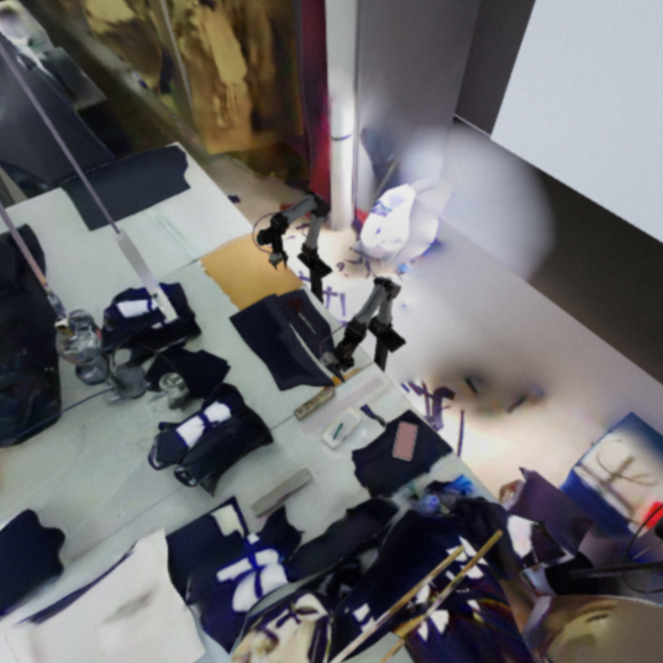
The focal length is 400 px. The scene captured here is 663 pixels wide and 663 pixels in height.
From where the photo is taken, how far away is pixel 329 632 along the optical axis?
1319mm

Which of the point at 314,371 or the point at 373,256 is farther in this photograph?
the point at 373,256

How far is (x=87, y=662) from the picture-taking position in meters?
1.31

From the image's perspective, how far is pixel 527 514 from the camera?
6.557ft

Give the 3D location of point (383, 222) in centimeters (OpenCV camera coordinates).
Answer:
(38.4, -80.1, 304.9)

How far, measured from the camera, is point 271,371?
1994 millimetres

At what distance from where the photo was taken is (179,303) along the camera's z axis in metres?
2.21

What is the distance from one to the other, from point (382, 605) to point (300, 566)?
0.37m

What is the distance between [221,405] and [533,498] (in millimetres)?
1646

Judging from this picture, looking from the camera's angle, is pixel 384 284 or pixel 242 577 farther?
pixel 384 284

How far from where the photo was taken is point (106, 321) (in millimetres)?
2096

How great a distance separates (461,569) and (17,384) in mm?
2110

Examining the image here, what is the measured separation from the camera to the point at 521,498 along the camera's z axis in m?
2.05

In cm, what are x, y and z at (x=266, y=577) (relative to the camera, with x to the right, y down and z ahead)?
(-24.4, 91.5, 143.9)

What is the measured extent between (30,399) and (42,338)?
13.25 inches

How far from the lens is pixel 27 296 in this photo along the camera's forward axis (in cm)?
220.5

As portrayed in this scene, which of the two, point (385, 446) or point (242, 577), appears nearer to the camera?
point (242, 577)
